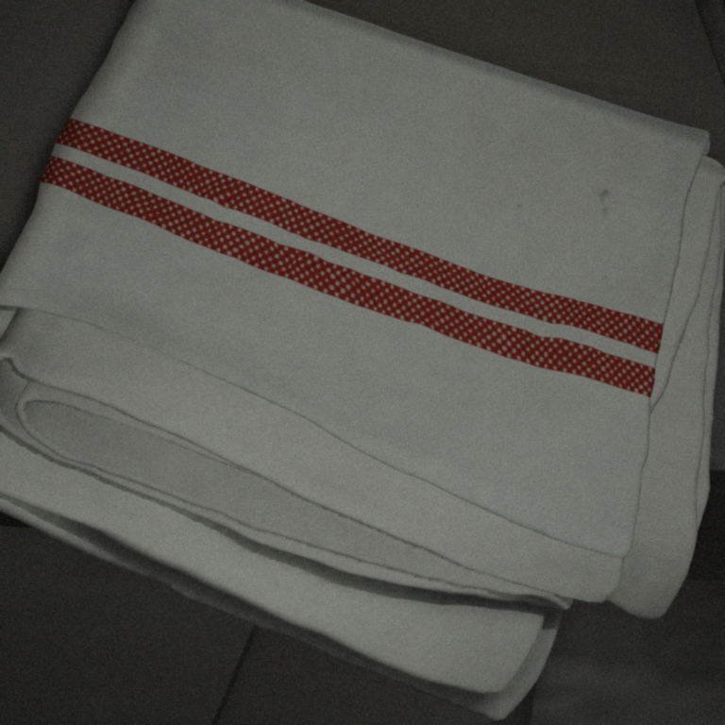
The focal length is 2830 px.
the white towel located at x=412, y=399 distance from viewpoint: 60 cm
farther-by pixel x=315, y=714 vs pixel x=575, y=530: 14 cm
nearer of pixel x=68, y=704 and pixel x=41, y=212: pixel x=41, y=212
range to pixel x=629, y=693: 71 cm
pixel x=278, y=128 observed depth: 65 cm
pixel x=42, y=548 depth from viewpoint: 66 cm
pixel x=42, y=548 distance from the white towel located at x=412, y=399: 11 cm
